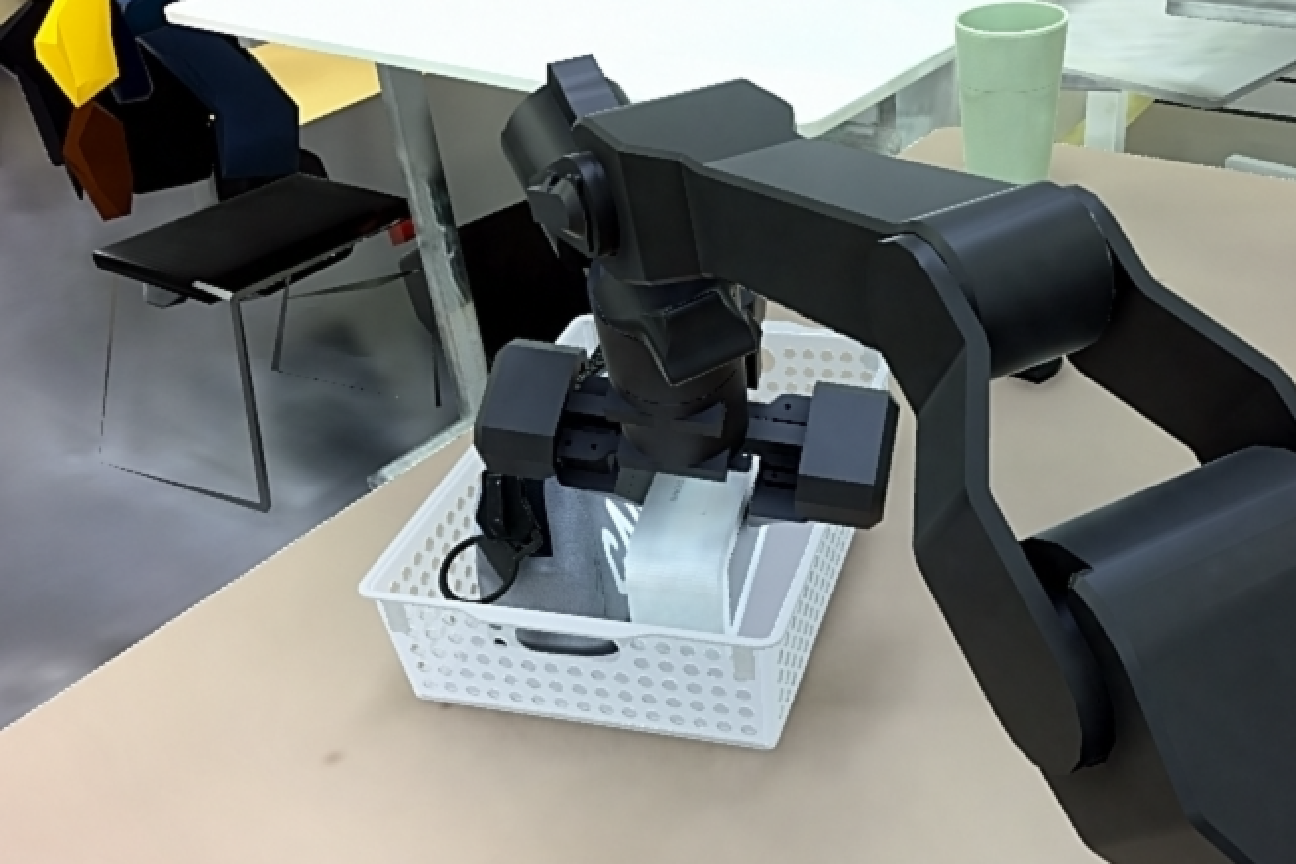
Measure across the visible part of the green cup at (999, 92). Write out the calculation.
Actual span ≈ 7.8 cm
Opposite edges: (959, 92), (1060, 92)
Apparent span = 1060 − 959 = 101 px
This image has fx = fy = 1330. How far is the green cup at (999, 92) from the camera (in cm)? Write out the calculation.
Distance = focal length × actual span ÷ apparent span = 1330 × 7.8 ÷ 101 = 102.7 cm
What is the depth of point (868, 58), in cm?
152.1
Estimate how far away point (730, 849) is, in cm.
58.6
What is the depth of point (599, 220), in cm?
43.2
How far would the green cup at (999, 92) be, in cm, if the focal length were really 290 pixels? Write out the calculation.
Distance = focal length × actual span ÷ apparent span = 290 × 7.8 ÷ 101 = 22.4 cm
